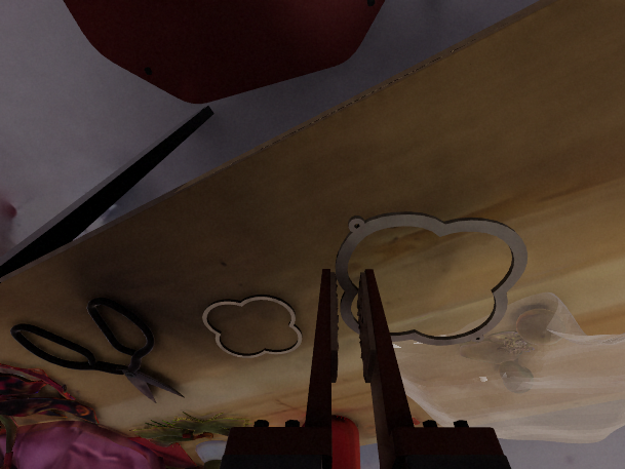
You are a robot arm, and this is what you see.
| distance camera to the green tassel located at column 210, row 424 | 13.8 inches |
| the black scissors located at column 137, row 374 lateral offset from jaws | 7.3 inches to the left |
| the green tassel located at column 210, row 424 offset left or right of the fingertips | 5.7 inches to the left |
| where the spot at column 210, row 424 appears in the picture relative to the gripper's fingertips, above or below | below |
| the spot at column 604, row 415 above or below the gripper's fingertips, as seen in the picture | below |
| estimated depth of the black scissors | 11.0 inches |
